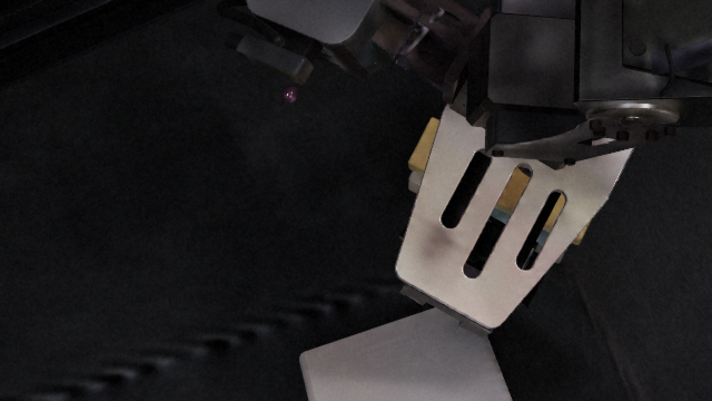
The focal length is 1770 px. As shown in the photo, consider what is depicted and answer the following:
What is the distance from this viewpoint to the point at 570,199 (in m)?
0.618

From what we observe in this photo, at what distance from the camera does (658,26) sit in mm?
488

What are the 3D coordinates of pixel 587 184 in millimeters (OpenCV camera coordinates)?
(81, -6, 620)

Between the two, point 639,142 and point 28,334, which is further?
point 28,334

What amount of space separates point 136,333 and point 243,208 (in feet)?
0.227

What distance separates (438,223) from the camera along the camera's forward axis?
0.612 meters

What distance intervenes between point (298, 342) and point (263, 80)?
115 millimetres

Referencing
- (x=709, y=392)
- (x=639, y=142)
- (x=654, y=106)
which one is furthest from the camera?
(x=709, y=392)

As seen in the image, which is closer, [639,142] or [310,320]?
[639,142]

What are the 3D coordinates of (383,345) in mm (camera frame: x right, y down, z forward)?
(11, 57, 696)

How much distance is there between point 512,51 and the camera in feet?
1.776

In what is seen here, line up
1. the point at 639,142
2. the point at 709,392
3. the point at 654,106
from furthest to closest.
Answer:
1. the point at 709,392
2. the point at 639,142
3. the point at 654,106

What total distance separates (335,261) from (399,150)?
5.5 cm

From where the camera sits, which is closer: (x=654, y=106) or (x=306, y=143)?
(x=654, y=106)

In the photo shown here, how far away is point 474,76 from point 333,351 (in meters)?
0.181

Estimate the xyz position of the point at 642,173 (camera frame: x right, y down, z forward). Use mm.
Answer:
(120, -11, 744)

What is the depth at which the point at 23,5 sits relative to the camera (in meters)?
0.757

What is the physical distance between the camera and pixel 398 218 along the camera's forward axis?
0.747m

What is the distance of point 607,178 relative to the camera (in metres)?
0.621

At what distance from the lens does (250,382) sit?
0.737 metres

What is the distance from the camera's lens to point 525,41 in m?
0.542

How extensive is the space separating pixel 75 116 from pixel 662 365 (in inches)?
10.68

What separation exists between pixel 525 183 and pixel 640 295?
2.78 inches
